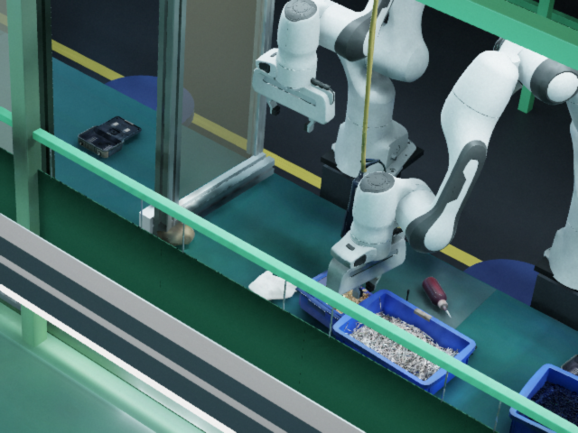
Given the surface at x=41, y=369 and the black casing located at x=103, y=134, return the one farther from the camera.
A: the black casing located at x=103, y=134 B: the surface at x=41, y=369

A

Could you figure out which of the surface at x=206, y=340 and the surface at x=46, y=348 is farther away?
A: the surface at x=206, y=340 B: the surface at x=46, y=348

B

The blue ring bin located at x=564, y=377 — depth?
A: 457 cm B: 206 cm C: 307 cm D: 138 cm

C

